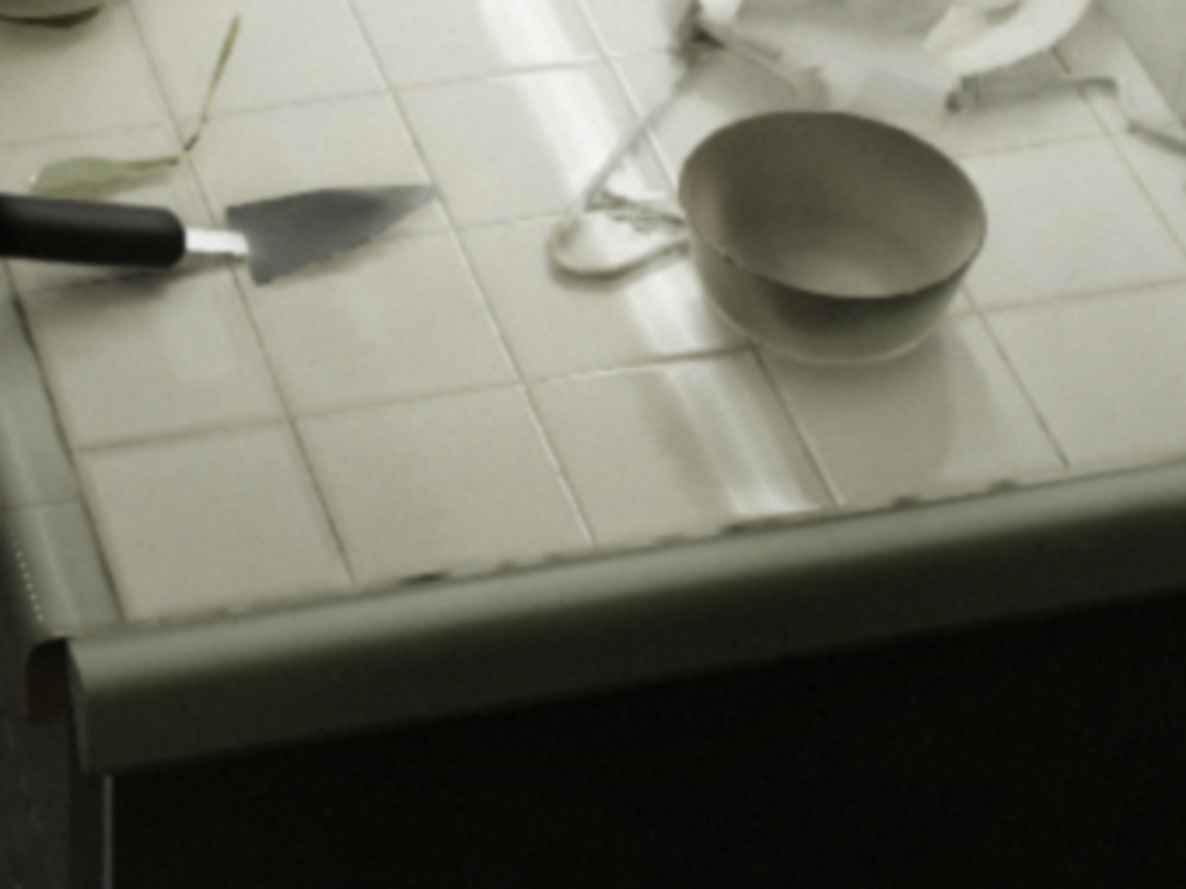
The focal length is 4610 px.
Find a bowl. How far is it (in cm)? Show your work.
Location: (858, 208)
Endpoints: (689, 236), (986, 236)
Size in the image = 986 - 689 = 297 px
Physical size ≈ 13.7 cm
Depth = focal length * physical size / size in the image = 4610 * 13.7 / 297 = 212.6 cm
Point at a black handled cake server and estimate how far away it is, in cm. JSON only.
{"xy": [75, 229], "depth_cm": 215.6}
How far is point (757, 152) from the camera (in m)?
2.18
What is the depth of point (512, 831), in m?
2.15
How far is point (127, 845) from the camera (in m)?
2.11
